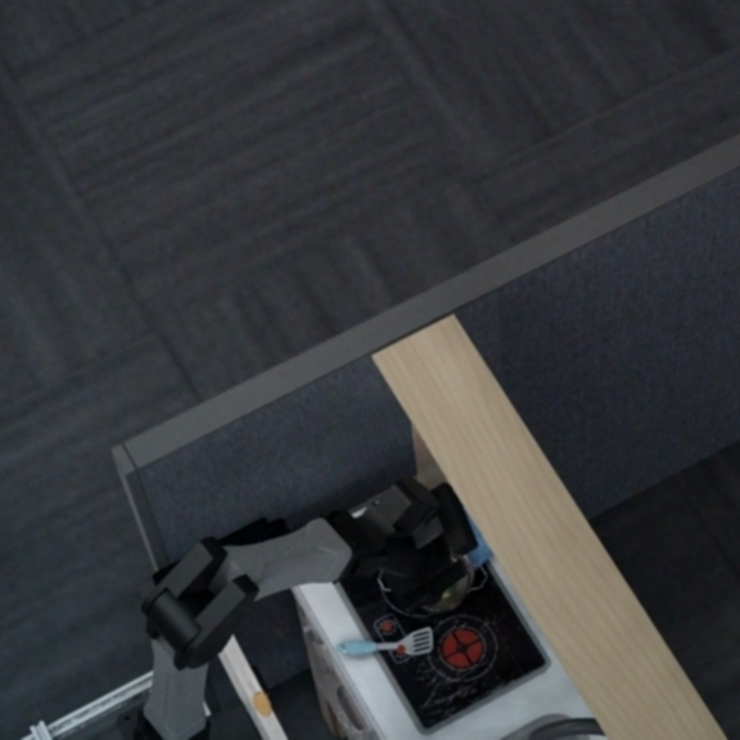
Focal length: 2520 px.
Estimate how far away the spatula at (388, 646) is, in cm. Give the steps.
Real span ≈ 10.9 cm
Opposite edges: (350, 653), (432, 639)
Span in pixels = √((432 - 350)² + (653 - 639)²) = 83 px
Depth = focal length × real span / span in pixels = 2520 × 10.9 / 83 = 330.9 cm
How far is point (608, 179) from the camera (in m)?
4.39
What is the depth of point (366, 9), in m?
4.58
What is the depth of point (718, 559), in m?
4.05
